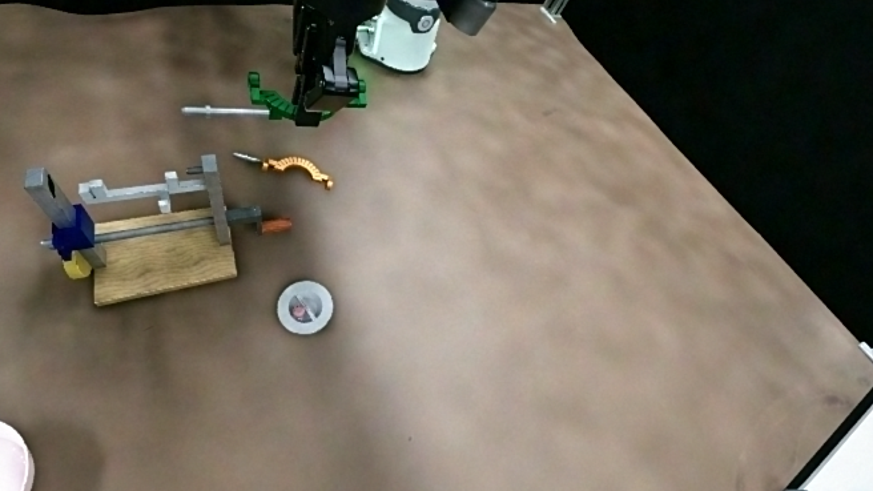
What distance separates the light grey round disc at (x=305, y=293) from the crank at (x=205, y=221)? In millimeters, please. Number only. 163
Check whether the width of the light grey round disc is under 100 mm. yes
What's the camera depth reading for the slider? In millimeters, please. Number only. 435
